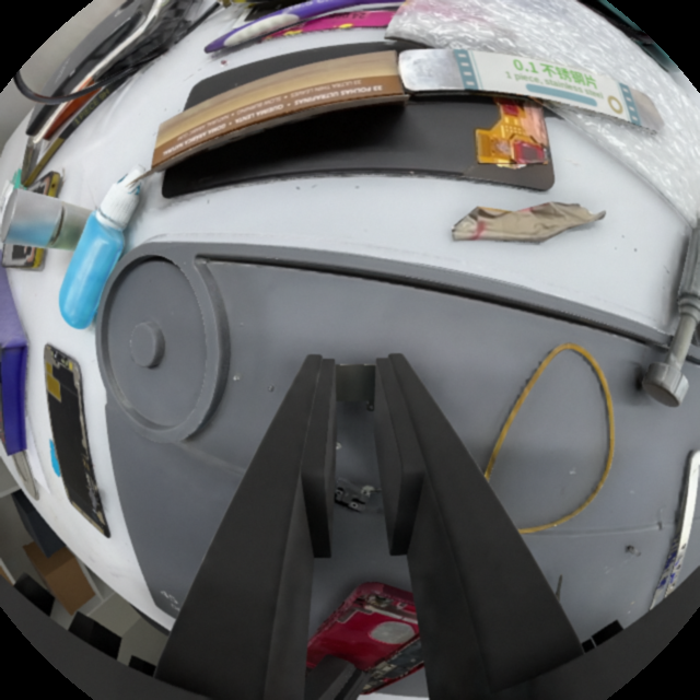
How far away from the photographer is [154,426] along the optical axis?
0.360 ft

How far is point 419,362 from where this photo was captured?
8.9 centimetres

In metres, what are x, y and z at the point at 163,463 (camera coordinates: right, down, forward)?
(-0.088, 0.053, 0.115)

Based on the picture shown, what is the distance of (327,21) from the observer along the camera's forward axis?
79 millimetres

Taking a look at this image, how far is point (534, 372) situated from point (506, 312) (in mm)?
21

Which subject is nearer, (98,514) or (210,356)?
(210,356)

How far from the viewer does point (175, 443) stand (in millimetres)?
112

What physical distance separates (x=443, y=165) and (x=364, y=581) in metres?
0.16

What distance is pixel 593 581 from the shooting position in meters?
0.08

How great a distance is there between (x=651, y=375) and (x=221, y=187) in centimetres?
16.8

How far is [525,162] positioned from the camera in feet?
0.24

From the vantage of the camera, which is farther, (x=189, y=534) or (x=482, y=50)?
(x=189, y=534)

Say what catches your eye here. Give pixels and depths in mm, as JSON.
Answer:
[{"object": "black display panel", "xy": [522, 148], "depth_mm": 72}, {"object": "yellow rubber band", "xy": [498, 443], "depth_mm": 84}, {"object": "purple white toothbrush", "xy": [260, 24], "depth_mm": 77}, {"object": "black phone screen", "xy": [60, 416], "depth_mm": 139}, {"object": "small cover plate", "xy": [362, 387], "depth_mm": 76}, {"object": "brown packet", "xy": [275, 103], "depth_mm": 82}]

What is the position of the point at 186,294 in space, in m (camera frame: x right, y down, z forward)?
(-0.063, -0.021, 0.102)

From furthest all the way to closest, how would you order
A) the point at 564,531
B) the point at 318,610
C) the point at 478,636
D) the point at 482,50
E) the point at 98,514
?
1. the point at 98,514
2. the point at 318,610
3. the point at 564,531
4. the point at 482,50
5. the point at 478,636

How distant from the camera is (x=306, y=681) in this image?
0.09 metres

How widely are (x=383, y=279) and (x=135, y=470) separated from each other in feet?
0.51

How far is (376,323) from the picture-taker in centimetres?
9.1
